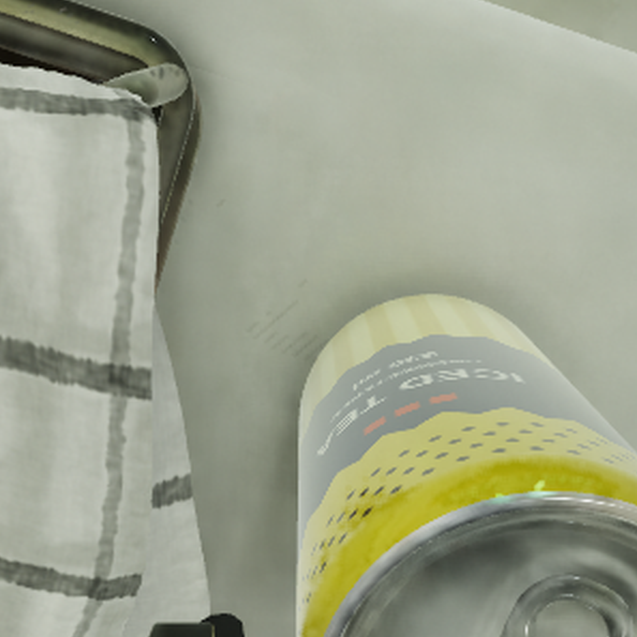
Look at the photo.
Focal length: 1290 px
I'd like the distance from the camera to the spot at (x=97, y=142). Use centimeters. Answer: 21.3
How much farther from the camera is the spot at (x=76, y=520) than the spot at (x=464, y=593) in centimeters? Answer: 8.4
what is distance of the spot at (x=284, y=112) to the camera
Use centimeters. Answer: 27.5
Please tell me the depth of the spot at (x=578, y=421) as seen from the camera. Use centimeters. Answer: 17.2
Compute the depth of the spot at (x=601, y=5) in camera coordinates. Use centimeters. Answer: 26.9
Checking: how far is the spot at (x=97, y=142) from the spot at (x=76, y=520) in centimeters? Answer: 6.6
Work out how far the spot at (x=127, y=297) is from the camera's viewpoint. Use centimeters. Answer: 21.7
